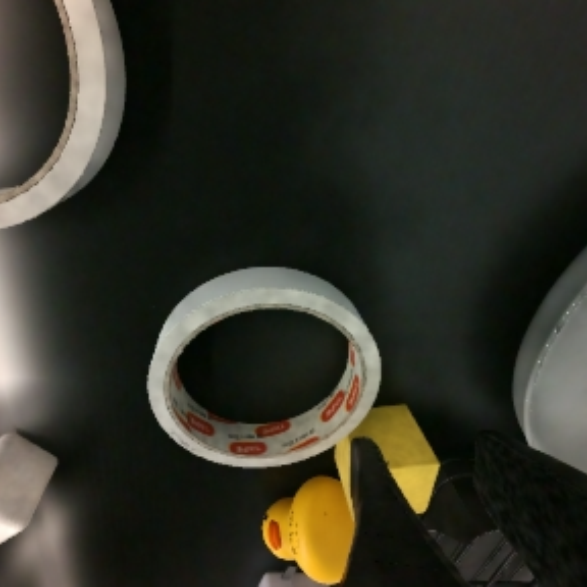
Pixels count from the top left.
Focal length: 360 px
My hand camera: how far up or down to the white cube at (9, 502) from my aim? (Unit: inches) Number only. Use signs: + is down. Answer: +1.4
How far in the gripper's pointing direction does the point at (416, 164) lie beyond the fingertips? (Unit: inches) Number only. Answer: 1.1
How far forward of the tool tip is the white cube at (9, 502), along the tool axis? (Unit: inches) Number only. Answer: 0.9
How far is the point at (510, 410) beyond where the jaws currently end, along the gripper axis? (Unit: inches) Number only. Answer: 2.9
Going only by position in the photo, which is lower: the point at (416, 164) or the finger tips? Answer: the finger tips
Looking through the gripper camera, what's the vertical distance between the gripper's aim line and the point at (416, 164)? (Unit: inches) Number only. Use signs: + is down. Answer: -3.7
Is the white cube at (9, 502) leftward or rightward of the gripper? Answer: left
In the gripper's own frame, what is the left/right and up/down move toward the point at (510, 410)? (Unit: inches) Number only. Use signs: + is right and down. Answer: [+3.1, +0.9]
